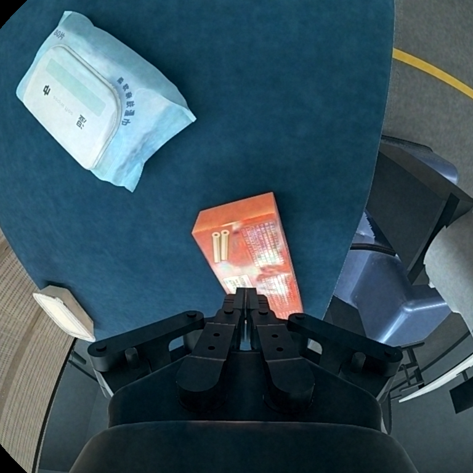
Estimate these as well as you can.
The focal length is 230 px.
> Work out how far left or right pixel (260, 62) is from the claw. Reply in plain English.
It comes to 12 millimetres to the right.
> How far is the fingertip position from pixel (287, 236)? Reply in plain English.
It measures 148 millimetres.
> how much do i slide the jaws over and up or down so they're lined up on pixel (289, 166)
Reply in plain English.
Jog 44 millimetres to the right and 108 millimetres up.
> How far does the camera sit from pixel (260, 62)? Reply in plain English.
Depth: 161 millimetres.
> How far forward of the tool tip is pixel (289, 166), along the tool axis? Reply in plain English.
About 90 millimetres, forward only.
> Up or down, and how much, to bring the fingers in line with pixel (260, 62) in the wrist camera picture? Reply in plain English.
A correction of 199 millimetres up.
